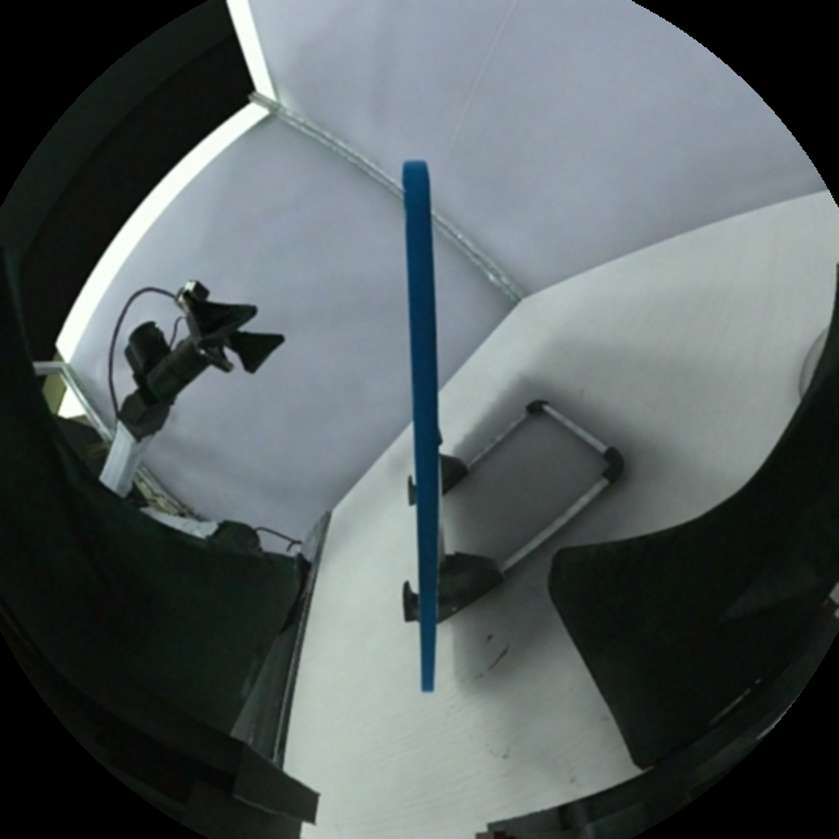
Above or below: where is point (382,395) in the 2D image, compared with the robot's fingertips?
Point (382,395) appears above the robot's fingertips in the 2D image.
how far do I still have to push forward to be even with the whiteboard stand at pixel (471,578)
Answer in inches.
2.3 in from the fingertips.
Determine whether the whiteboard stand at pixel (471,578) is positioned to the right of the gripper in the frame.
Yes
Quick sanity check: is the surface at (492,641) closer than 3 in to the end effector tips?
No
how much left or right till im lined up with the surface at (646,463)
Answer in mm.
126 mm right, roughly.
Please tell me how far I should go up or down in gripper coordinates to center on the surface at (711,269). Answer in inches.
It's 5.9 in up.
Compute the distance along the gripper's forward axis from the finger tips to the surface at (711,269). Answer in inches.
Something like 5.2 in.
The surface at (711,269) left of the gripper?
No
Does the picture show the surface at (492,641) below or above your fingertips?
The surface at (492,641) appears below the fingertips in the picture.
